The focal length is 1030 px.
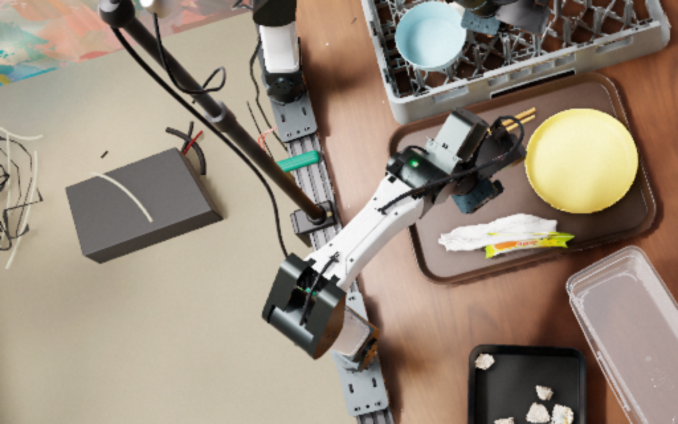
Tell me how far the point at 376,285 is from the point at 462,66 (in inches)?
16.70

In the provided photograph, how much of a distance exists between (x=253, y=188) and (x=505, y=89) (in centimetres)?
104.9

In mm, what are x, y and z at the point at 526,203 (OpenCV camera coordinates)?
(320, -15, 1763)

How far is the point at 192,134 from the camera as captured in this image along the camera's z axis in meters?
2.77

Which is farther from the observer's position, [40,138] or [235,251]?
[40,138]

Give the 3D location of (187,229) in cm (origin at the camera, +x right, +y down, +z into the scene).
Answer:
(-39.2, 4.6, 267.3)

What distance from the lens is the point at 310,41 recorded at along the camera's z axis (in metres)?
1.93

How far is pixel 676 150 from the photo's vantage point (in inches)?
68.52

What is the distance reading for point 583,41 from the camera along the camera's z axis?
1.82 metres

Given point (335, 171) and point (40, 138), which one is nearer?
point (335, 171)

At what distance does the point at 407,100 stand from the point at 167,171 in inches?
41.47

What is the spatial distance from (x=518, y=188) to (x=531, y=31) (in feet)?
1.01

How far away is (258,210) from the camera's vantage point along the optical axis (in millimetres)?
2674

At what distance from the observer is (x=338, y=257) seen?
4.332ft

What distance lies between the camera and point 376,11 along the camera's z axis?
189.9 centimetres

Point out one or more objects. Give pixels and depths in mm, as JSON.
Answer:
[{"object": "black tray", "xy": [498, 386], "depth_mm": 1693}, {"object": "light blue bowl", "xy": [433, 49], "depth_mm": 1769}, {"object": "grey dish rack", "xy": [421, 107], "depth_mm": 1788}, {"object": "yellow plate", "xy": [596, 178], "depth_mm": 1748}, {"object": "yellow green snack wrapper", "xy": [505, 247], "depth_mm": 1742}, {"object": "white crumpled napkin", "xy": [452, 241], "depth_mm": 1758}]

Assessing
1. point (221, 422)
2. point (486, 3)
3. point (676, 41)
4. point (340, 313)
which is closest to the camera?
point (340, 313)

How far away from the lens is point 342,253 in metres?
1.32
